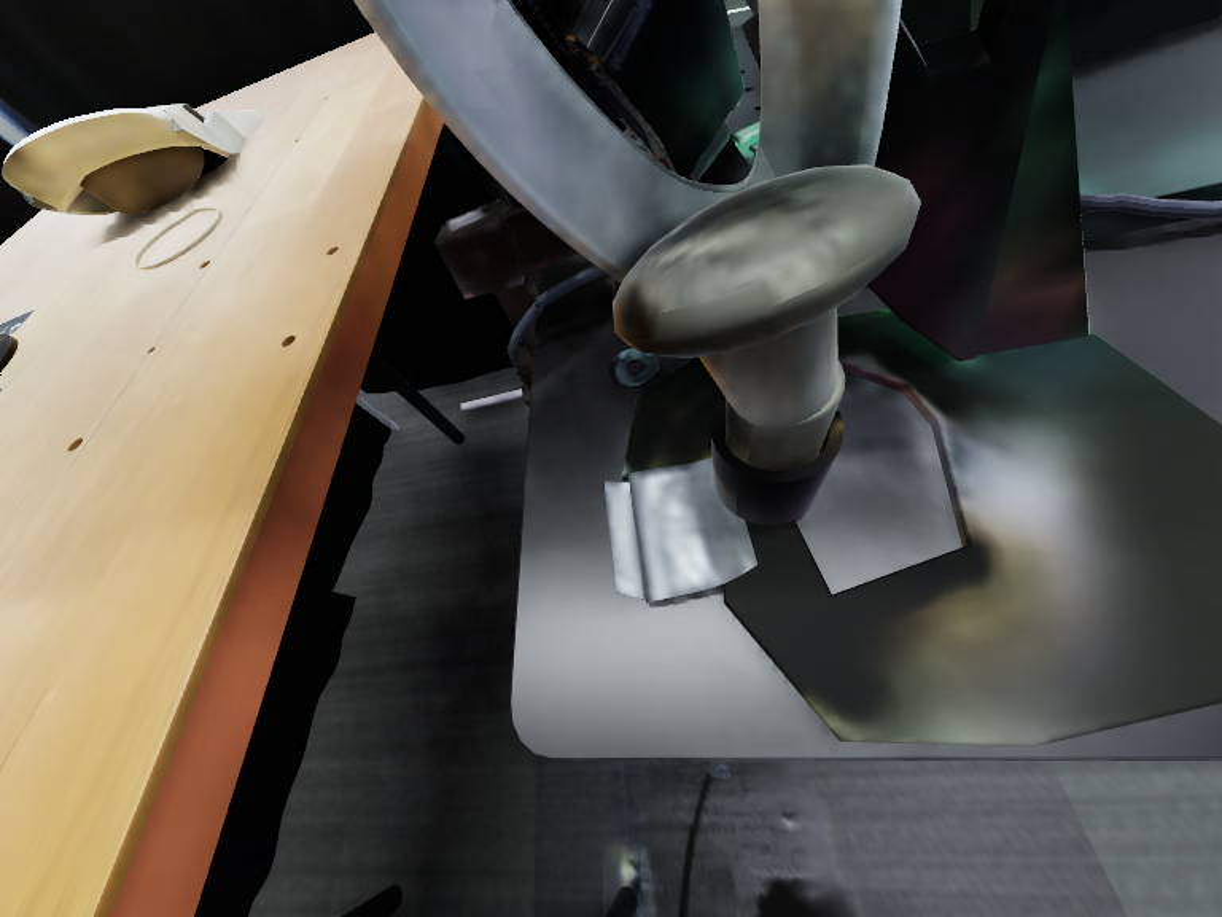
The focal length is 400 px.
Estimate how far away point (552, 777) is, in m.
0.815
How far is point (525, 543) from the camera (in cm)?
14.4
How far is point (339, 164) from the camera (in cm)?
33.1
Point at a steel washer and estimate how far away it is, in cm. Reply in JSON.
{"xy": [616, 368], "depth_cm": 17.1}
